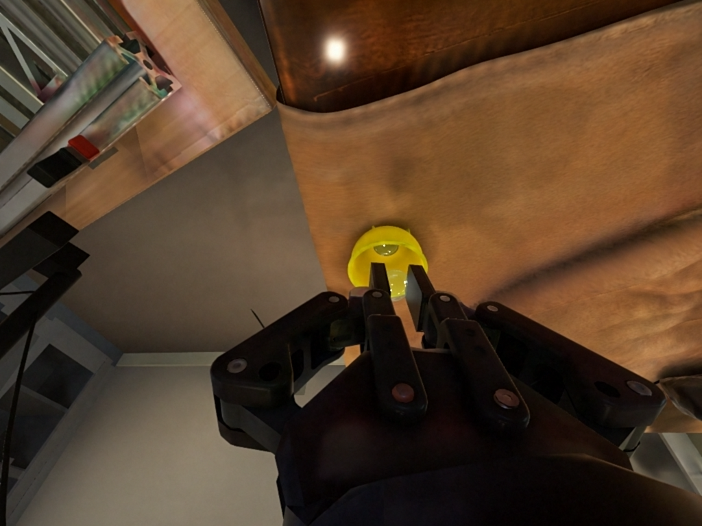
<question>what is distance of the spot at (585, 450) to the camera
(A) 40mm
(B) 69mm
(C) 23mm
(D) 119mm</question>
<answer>(B)</answer>
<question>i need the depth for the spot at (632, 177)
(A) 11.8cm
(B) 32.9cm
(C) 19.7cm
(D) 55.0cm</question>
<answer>(C)</answer>
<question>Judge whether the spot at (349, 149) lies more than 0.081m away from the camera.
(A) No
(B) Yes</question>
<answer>(B)</answer>
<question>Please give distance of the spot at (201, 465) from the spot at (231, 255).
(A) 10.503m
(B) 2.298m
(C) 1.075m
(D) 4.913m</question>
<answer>(C)</answer>
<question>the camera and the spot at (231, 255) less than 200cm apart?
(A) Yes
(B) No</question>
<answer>(A)</answer>
